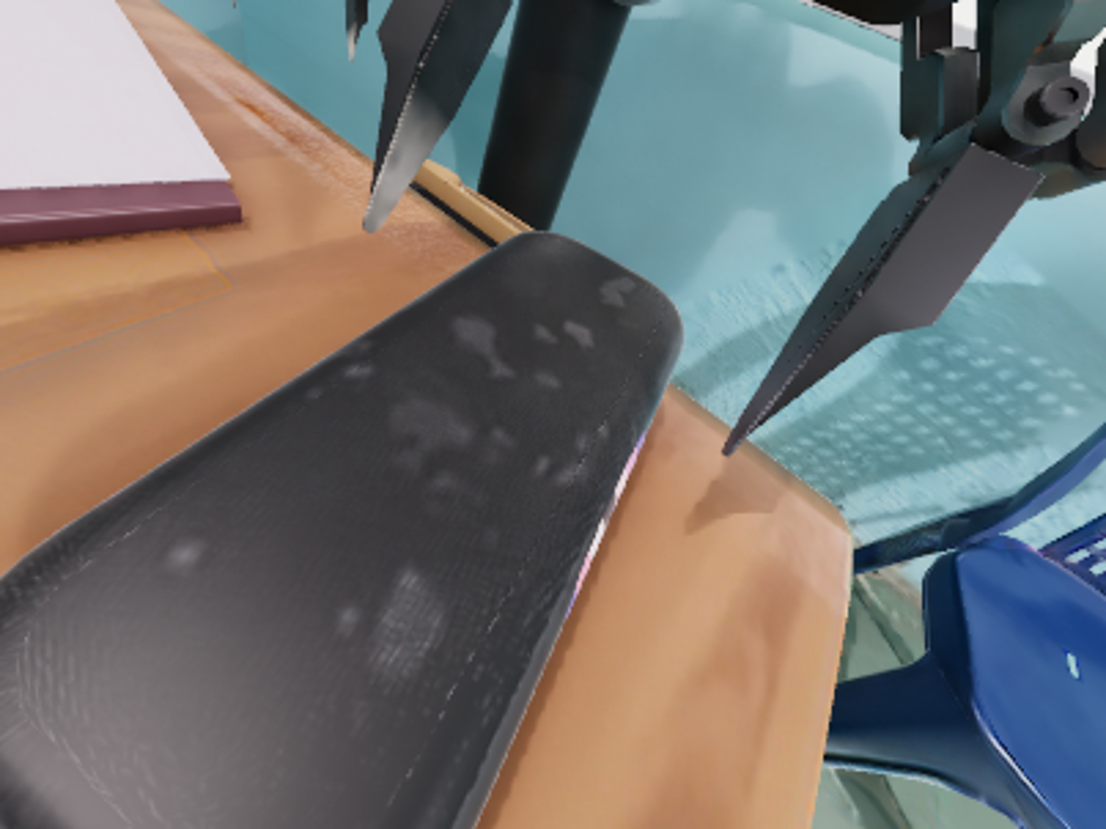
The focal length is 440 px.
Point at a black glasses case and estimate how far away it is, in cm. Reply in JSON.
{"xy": [399, 517], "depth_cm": 6.3}
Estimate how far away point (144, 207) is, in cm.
13.0
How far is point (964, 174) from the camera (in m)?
0.067
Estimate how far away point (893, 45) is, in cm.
68.8
